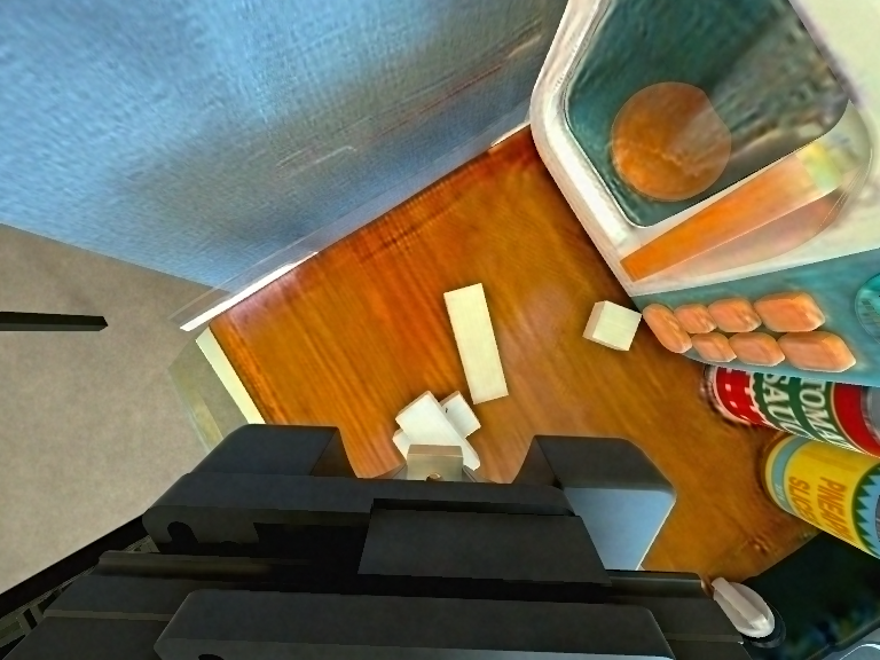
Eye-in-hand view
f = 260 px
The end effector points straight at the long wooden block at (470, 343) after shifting 26 mm right and 43 mm up.
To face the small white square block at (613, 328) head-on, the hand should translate 133 mm right and 55 mm up.
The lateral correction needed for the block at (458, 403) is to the right.
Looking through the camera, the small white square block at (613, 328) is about 198 mm away.
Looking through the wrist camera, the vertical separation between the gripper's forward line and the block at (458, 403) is 3 mm up.
